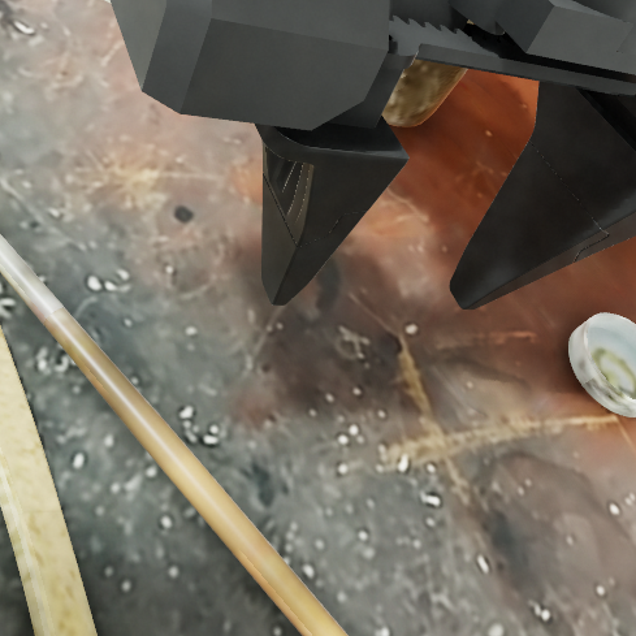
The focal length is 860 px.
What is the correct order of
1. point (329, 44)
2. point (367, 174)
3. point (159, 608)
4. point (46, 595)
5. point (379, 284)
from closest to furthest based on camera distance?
point (329, 44)
point (367, 174)
point (46, 595)
point (159, 608)
point (379, 284)

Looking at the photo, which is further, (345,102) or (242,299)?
(242,299)

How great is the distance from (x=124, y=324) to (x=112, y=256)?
2.5 cm

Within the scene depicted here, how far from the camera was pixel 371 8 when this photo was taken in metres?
0.144

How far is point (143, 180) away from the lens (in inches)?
11.29

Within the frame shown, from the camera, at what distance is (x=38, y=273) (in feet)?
0.821

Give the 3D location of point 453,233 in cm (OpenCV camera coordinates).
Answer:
(5.4, -3.4, 34.3)

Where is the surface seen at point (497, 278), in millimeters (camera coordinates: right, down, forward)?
(51, -11, 249)

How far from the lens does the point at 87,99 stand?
29.5 centimetres

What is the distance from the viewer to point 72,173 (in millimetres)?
275

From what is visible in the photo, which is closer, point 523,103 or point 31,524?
point 31,524

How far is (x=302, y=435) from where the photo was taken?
261 millimetres

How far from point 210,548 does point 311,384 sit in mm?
64

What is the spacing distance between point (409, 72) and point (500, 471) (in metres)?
0.157

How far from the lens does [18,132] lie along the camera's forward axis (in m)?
0.274

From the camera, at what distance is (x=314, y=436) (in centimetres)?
26.3
